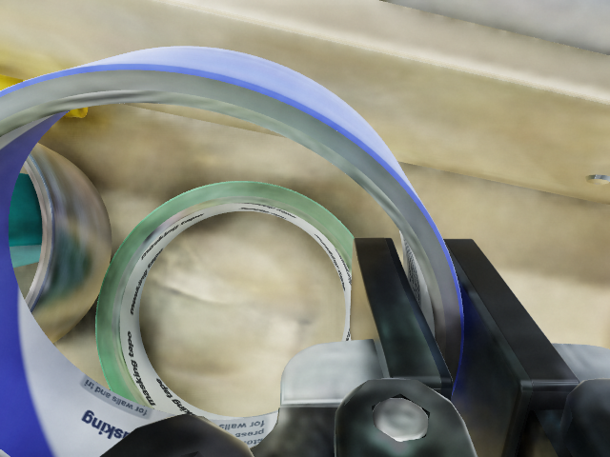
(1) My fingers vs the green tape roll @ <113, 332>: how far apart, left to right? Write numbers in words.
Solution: left by eighty millimetres
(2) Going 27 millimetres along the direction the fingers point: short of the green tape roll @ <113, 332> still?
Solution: yes
